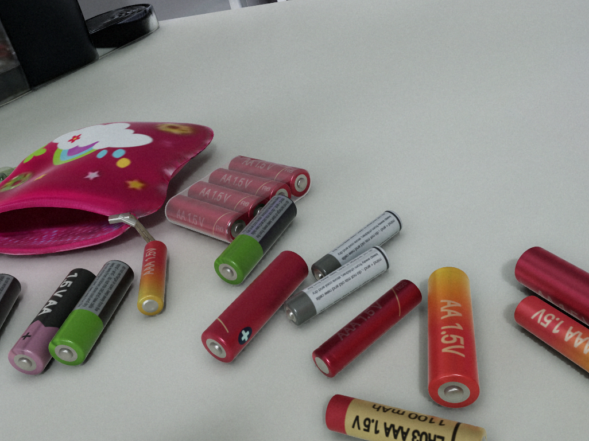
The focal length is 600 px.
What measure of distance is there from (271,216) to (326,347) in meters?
0.086

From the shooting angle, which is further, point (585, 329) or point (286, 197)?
point (286, 197)

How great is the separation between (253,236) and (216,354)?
0.060 metres

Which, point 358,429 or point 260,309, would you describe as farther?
point 260,309

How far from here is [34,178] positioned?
0.317m

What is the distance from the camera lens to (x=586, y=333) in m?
0.167

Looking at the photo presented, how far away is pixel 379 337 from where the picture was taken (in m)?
0.197

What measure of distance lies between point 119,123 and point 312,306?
19.7 centimetres

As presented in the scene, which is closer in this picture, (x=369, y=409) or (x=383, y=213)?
(x=369, y=409)

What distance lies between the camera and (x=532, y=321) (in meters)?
0.179

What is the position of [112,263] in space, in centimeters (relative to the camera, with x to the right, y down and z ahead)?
(-7.7, 1.8, 26.0)

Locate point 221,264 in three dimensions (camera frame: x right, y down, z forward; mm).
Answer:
(-29, 17, 243)

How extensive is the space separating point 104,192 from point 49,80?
409 millimetres

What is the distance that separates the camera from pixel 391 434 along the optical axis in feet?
0.520

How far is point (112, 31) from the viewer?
0.692m

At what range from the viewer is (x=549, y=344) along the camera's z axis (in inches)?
6.92

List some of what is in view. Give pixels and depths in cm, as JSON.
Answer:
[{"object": "yellow tipped orange battery", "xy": [446, 385], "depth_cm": 16.5}, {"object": "white battery", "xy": [361, 267], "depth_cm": 22.1}, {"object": "pink zip pouch", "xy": [48, 204], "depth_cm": 28.8}]

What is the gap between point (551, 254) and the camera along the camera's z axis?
193 mm
